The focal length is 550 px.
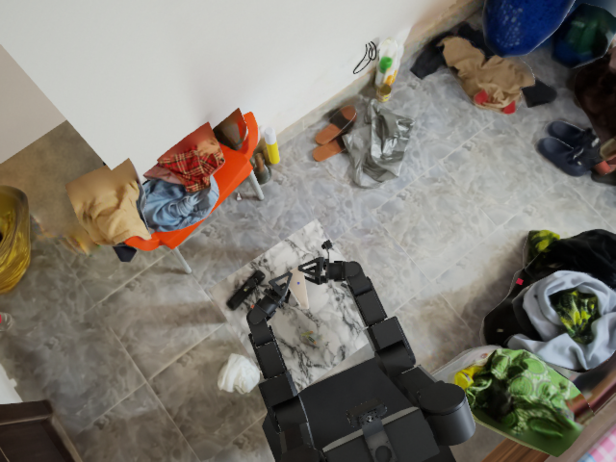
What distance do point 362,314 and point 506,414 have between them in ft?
2.118

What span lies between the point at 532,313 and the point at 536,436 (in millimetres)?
465

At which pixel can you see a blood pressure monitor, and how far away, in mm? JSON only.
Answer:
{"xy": [297, 290], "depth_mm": 1743}

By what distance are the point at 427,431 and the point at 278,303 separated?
24.43 inches

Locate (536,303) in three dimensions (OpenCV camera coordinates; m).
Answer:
(0.879, 0.280, 2.099)

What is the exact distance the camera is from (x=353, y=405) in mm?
2033

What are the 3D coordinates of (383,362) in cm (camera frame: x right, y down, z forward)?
(23.6, 41.0, 170.4)

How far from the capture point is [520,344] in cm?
213.0

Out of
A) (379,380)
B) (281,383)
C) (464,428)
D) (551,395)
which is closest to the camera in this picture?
(464,428)

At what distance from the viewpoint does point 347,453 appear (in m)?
1.319

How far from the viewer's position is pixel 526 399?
1.884 m

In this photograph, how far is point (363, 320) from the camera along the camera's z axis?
5.781 ft

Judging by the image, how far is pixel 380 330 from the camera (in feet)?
5.683

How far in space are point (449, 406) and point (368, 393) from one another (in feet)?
2.423

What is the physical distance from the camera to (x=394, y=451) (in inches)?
52.09

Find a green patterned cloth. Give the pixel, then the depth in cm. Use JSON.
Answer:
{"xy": [498, 397], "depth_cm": 192.4}

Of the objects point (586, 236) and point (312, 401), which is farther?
point (586, 236)

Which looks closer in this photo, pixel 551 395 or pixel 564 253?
pixel 551 395

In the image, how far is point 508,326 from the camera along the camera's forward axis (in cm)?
222.5
